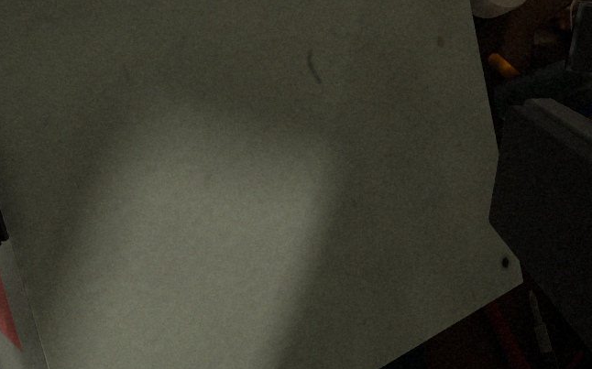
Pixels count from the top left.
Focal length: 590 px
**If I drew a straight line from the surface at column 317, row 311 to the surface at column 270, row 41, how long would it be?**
7.2 cm

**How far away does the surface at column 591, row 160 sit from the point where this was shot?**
6.6 cm

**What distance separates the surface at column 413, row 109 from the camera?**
18.2 cm

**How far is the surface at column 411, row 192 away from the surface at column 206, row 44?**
7.7 cm

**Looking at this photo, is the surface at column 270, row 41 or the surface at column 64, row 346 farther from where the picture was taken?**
The surface at column 270, row 41

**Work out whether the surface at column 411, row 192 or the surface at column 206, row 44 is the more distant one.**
The surface at column 411, row 192

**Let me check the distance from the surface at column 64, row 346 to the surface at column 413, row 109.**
11.8 cm

